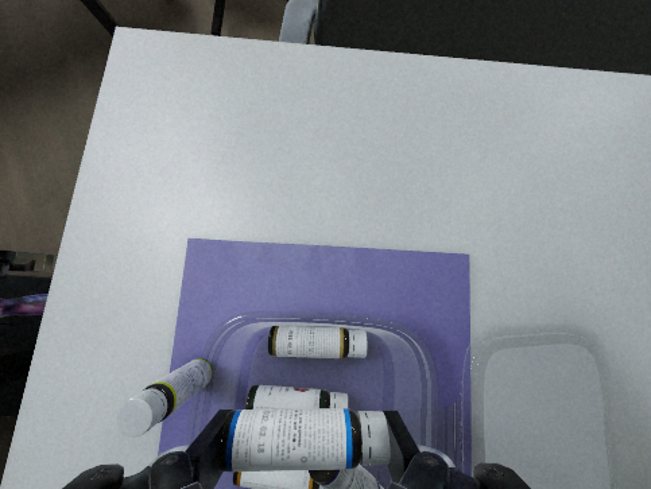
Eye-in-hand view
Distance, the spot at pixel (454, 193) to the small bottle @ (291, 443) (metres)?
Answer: 0.236 metres.
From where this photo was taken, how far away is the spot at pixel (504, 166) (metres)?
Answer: 0.253 metres.
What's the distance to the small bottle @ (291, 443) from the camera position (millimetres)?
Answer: 117 millimetres.
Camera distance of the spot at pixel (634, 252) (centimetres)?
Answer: 23.9 centimetres.
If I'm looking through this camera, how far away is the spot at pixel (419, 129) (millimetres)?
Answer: 260 millimetres.
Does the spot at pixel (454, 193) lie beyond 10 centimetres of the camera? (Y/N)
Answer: Y.
